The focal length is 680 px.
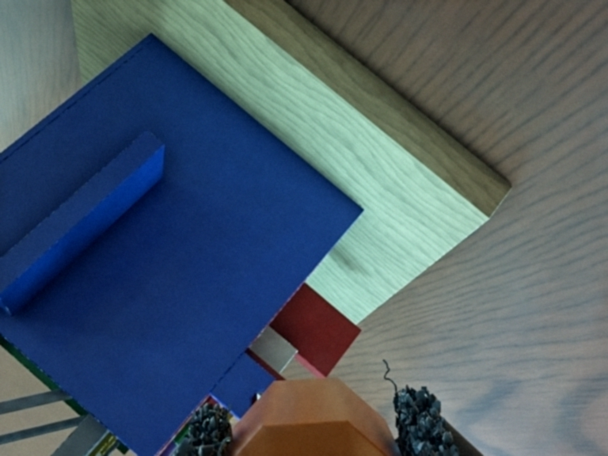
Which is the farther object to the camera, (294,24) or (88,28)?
(88,28)

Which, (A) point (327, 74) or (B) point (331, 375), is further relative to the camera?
(B) point (331, 375)

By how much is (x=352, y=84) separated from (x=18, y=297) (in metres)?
0.13

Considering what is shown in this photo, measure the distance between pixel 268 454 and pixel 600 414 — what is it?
10.41 inches

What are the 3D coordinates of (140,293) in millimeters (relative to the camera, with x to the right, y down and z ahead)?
(-56, 22, 232)

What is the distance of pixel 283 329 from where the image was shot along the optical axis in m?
0.29

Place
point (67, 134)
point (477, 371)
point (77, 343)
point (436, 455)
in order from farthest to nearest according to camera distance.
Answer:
point (477, 371) → point (67, 134) → point (77, 343) → point (436, 455)

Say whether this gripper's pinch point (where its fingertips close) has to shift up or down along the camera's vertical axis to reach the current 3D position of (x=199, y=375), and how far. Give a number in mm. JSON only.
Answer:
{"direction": "down", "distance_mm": 21}

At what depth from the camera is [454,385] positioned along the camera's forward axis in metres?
0.37

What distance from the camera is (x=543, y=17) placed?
174mm

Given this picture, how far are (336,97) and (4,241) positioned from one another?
0.396 ft

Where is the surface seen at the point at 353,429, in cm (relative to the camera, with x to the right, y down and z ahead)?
(0.5, 2.1, 7.2)

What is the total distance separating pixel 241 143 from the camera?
10.31 inches

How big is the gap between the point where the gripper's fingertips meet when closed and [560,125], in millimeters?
142

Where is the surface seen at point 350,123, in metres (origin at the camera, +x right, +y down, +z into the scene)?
(0.016, -0.035, 0.230)

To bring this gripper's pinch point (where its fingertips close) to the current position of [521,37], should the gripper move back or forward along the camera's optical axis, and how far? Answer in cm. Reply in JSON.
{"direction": "forward", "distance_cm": 9.4}

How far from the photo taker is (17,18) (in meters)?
0.39

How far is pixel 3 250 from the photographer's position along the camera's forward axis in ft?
0.75

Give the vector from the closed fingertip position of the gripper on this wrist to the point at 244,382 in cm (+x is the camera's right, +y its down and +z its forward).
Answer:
(-2.1, 2.4, 14.1)

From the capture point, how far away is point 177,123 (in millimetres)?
259

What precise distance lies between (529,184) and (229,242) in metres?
0.10

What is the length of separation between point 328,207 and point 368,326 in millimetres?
145

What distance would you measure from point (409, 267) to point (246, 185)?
0.07 metres

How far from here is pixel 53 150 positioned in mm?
244

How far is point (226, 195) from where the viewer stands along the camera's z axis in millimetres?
253

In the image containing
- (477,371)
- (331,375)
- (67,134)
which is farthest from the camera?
(331,375)

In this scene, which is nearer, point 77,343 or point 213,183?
point 77,343
